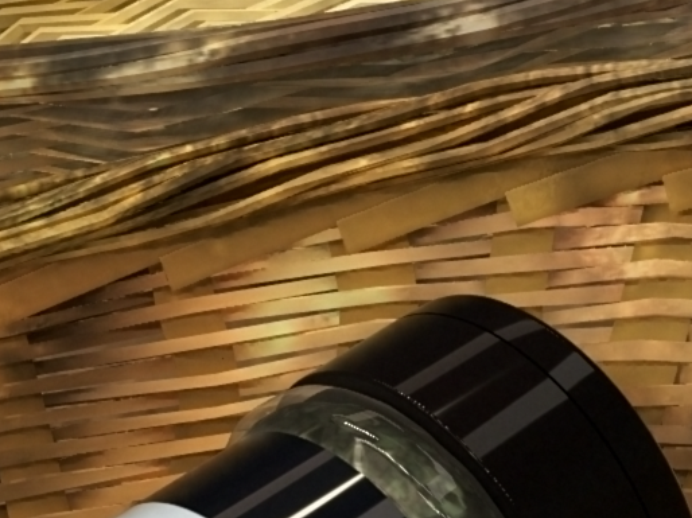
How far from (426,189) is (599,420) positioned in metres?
0.059

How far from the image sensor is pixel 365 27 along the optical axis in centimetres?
54.0

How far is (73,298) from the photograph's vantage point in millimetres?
521

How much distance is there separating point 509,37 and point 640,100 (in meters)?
0.035

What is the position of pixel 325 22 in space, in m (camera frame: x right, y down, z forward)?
(-0.002, -0.028, 0.540)

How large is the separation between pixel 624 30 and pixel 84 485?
91 mm

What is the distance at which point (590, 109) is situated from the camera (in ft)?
1.691

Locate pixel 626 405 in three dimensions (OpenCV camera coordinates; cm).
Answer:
(2.9, 1.5, 47.4)

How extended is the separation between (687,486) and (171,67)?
0.263ft

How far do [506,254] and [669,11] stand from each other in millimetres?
47

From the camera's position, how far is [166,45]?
0.538 meters

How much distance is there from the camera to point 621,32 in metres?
0.557

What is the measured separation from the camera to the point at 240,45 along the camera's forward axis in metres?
0.538

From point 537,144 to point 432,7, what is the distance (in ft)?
0.102

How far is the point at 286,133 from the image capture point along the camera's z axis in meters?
0.524

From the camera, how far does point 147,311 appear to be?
52.2 centimetres

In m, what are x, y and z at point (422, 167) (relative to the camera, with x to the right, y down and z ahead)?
(0.009, -0.010, 0.519)

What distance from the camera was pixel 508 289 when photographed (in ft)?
1.718
